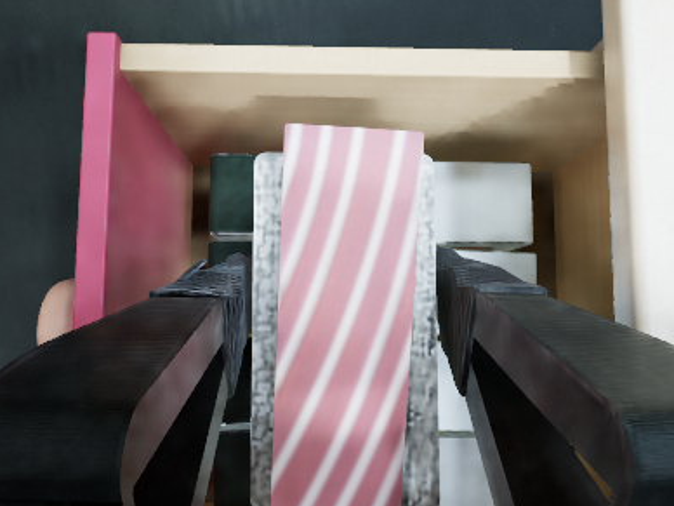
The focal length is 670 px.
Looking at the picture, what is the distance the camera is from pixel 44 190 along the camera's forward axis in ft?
0.721

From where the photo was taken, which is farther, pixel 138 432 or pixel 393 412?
pixel 393 412

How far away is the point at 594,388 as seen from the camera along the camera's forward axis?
7.8 cm

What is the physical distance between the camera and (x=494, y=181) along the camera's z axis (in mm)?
171

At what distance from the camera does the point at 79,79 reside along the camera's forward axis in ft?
0.736

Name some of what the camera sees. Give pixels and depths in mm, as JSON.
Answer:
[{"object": "toy tuna slice", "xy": [339, 254], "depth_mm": 121}]

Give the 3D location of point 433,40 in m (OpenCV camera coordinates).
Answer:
(0.033, -0.073, 0.231)

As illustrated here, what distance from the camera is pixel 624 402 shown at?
0.074 m

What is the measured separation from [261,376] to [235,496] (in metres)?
0.047

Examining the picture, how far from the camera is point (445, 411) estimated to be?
164 mm

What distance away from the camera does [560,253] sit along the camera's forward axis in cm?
20.5

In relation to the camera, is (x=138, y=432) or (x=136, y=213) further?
(x=136, y=213)

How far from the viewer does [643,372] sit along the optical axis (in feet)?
0.271

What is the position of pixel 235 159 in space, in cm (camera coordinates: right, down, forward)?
(-2.6, -2.4, 16.8)

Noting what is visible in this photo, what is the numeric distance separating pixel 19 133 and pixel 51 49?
31 millimetres

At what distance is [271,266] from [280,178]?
0.059ft

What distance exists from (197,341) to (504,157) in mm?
123

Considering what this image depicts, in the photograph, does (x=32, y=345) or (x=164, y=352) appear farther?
(x=32, y=345)
